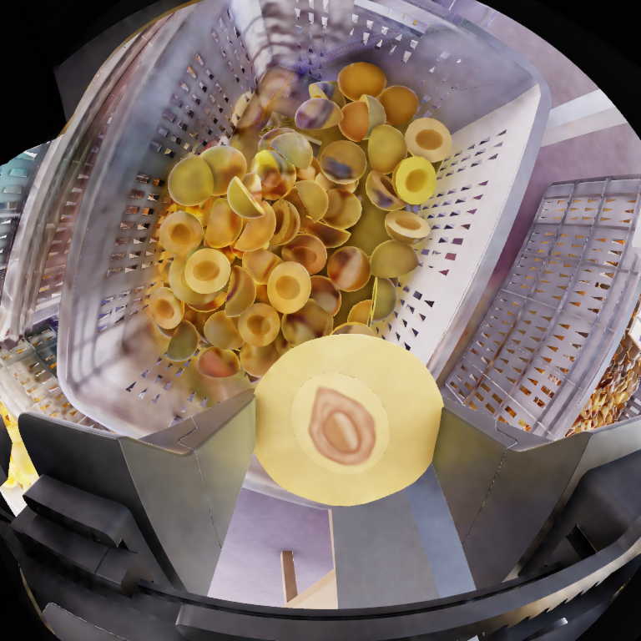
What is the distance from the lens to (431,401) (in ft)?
0.295

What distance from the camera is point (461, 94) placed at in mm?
283

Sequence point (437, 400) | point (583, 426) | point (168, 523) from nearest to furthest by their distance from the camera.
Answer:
point (168, 523)
point (437, 400)
point (583, 426)

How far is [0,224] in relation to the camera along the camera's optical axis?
0.176 m

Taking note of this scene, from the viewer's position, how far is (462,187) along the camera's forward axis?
1.044 feet

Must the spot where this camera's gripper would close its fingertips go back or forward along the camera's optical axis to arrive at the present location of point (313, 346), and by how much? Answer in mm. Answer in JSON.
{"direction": "back", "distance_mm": 19}

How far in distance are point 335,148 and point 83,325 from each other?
0.338 m

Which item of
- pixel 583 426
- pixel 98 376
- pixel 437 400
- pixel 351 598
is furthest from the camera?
pixel 583 426

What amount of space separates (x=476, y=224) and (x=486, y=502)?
259mm

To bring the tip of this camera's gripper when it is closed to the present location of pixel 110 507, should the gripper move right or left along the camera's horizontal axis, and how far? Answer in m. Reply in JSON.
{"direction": "left", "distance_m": 0.042}

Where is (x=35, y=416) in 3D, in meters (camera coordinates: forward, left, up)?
(0.035, 0.048, -0.016)

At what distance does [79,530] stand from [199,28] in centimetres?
36.0

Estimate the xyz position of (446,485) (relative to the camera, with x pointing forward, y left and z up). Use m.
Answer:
(0.081, -0.039, -0.051)

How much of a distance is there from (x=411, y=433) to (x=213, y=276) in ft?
1.034

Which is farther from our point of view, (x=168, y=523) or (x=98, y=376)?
(x=98, y=376)

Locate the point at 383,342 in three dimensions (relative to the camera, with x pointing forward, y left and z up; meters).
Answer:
(0.091, -0.019, -0.007)

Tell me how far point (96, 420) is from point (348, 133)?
444mm

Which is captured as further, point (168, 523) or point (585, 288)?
point (585, 288)

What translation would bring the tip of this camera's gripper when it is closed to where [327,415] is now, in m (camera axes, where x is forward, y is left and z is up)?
(-0.015, 0.005, 0.001)

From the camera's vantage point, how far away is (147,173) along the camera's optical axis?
26.1 cm

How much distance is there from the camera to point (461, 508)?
0.071 m

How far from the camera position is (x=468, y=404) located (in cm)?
46.0

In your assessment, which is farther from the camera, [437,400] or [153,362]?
[153,362]

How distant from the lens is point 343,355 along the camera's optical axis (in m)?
0.092

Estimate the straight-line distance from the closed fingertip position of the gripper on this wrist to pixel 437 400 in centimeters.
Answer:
3.6

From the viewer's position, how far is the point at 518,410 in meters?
0.346

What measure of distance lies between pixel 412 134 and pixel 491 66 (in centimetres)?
13.8
